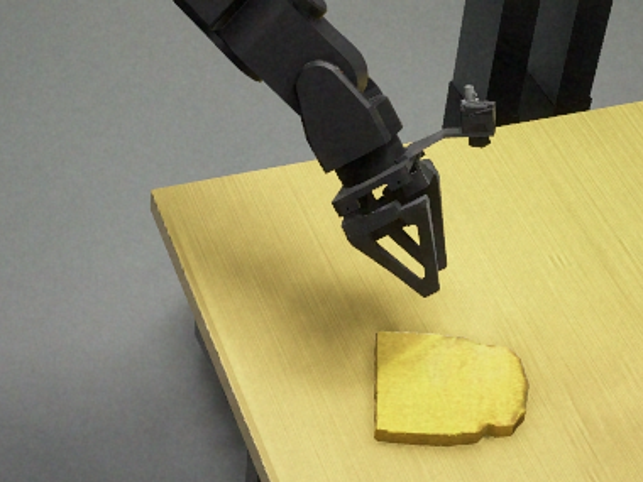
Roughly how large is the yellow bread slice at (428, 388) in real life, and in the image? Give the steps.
Physical size ~ 12.6 cm
Edges: (374, 388), (527, 388)
Apparent size = 527 - 374 = 153 px
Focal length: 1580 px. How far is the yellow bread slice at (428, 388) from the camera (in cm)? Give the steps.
Distance = focal length * physical size / apparent size = 1580 * 12.6 / 153 = 130.1 cm
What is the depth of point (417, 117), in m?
2.69
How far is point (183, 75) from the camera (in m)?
2.71
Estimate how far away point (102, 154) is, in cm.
255.6
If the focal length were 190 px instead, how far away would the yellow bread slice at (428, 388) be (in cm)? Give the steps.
Distance = focal length * physical size / apparent size = 190 * 12.6 / 153 = 15.6 cm
